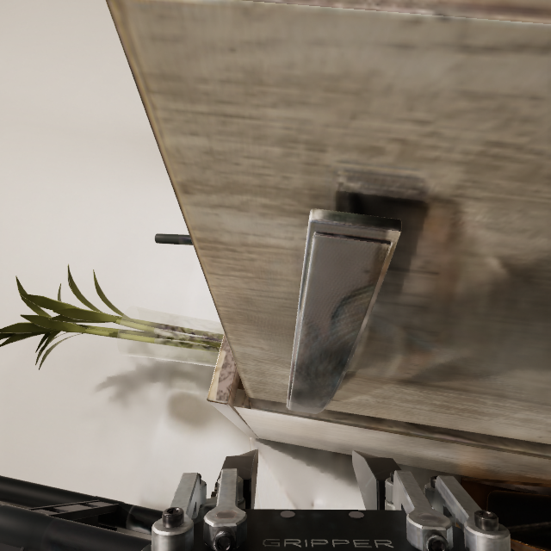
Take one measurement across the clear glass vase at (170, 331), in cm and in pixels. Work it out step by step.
Physical size ≈ 7.2 cm
Edges: (166, 359), (173, 313)
Apparent size = √((173 − 166)² + (359 − 313)²) = 47 px
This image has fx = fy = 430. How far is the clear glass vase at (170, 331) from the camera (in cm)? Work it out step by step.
Distance = focal length × physical size ÷ apparent size = 430 × 7.2 ÷ 47 = 65.9 cm
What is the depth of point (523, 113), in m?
0.082
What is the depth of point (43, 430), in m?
0.742
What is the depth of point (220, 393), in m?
0.339
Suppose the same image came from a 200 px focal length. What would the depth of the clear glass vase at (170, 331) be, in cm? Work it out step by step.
Distance = focal length × physical size ÷ apparent size = 200 × 7.2 ÷ 47 = 30.6 cm
